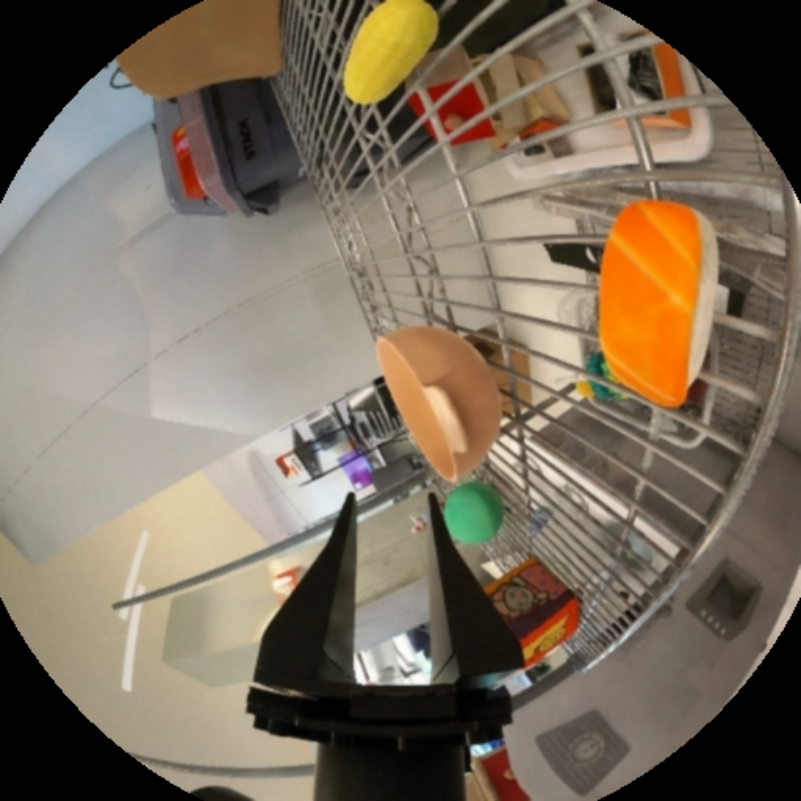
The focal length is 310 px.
What's the sideways correction so the jaws line up with the surface at (443, 357) (inches)?
Roughly 1.1 inches right for the surface at (443, 357).
Gripper needs to go left or right to reach the surface at (415, 424)?
Confirmed: right.
The surface at (446, 402) — how much sideways and how much up or down to line up (inches)?
You'd go 1.1 inches right and 1.1 inches up.
How far ahead, along the approach direction, is the surface at (443, 357) from the gripper fingers (inches)?
Something like 3.0 inches.
